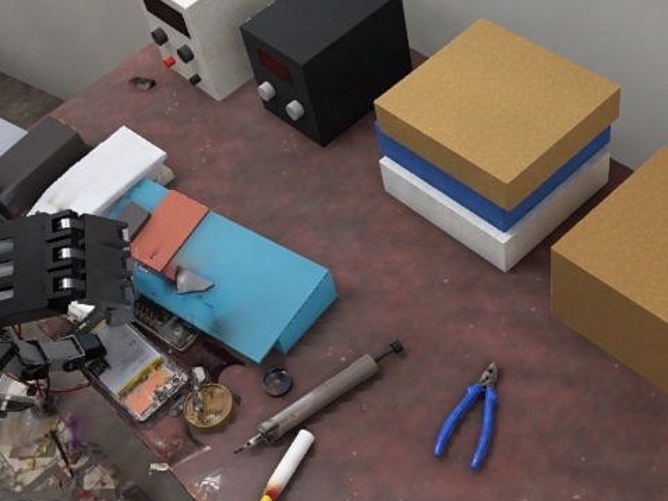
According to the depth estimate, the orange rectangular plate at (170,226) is 114.4 cm from the camera.
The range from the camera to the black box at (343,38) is 115.5 cm.
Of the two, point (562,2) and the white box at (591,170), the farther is point (562,2).
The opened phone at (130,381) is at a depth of 105.3 cm.
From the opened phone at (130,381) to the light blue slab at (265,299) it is 17.1 cm.
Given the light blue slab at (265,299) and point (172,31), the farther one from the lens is point (172,31).
